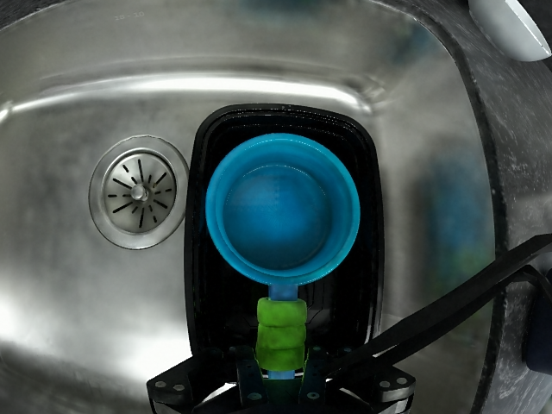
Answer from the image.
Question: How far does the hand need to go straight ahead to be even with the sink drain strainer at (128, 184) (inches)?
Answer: 1.5 inches.

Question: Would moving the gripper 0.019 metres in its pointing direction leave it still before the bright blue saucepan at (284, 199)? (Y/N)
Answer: Y.

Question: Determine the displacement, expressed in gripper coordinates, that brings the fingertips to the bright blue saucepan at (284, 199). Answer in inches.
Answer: Right: 0.2 inches, up: 4.7 inches and forward: 1.2 inches.

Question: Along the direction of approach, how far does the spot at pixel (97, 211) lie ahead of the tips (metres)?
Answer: 0.014 metres.

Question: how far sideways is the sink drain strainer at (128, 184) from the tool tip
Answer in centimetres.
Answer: Left: 16.1 centimetres.

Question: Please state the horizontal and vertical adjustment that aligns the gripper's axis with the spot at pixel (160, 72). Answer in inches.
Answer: Left: 4.8 inches and up: 9.9 inches.

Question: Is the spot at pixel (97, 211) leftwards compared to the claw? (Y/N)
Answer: Y.

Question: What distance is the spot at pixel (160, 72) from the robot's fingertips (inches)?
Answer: 11.0 inches.

